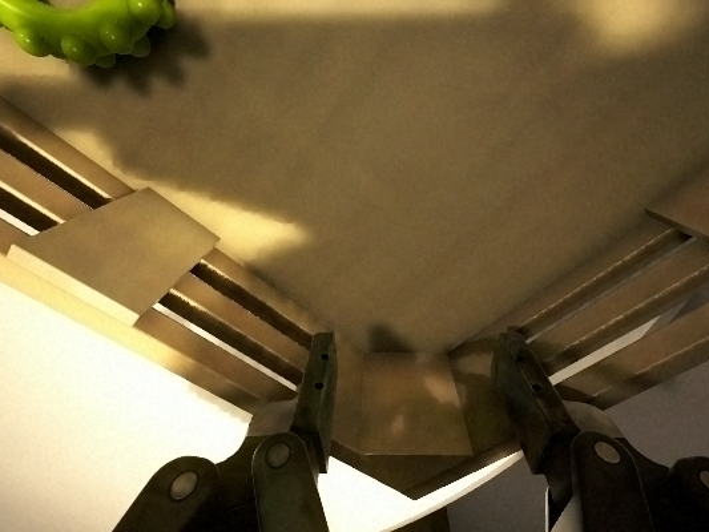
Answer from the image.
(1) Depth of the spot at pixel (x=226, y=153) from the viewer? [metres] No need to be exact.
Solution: About 0.11 m.
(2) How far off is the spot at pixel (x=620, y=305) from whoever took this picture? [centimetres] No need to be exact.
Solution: About 10 cm.
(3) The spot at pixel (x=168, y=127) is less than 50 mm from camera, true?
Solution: No.
